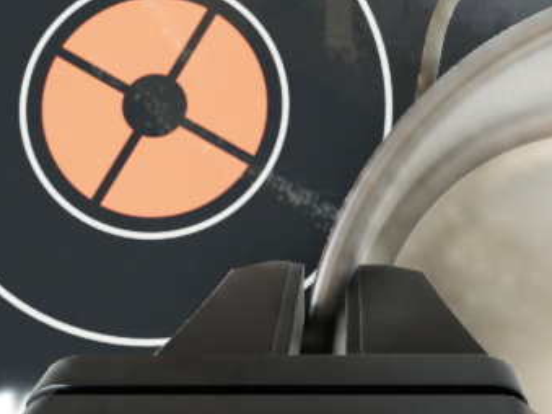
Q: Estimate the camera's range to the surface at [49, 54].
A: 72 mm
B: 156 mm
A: B
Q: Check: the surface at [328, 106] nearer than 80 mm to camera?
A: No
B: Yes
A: A
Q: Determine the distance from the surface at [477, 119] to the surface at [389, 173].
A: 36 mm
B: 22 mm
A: A
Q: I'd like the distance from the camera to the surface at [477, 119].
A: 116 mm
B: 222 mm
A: A
